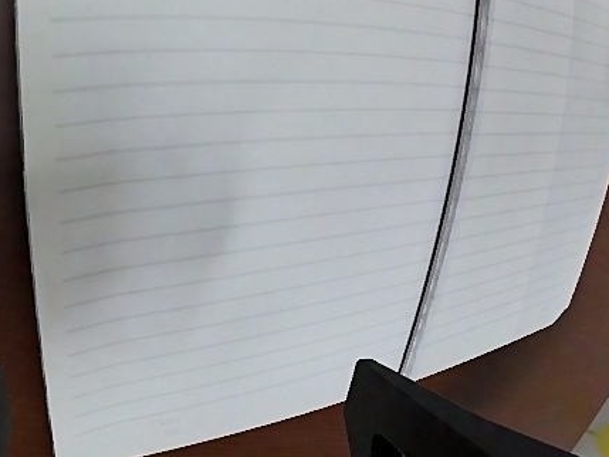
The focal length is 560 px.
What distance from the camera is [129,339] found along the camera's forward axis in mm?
151

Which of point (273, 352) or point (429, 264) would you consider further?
point (429, 264)

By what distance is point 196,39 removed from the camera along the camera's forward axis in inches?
4.97

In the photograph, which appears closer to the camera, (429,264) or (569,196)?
(429,264)

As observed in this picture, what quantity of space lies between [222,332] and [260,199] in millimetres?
44

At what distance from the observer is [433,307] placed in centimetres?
21.9

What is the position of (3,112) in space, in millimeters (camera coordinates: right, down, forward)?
(-69, -28, 115)

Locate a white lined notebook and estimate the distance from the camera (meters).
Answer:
(237, 145), 0.144 meters

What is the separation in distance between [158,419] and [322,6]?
0.134 metres

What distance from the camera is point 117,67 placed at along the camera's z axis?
118 mm

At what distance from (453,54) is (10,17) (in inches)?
5.23

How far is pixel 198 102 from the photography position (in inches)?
5.24

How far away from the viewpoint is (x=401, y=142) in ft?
0.578

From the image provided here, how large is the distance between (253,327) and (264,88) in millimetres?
74

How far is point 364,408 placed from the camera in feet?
0.329

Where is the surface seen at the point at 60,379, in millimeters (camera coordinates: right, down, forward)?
(-66, 43, 140)

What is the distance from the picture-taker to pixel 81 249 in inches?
5.11
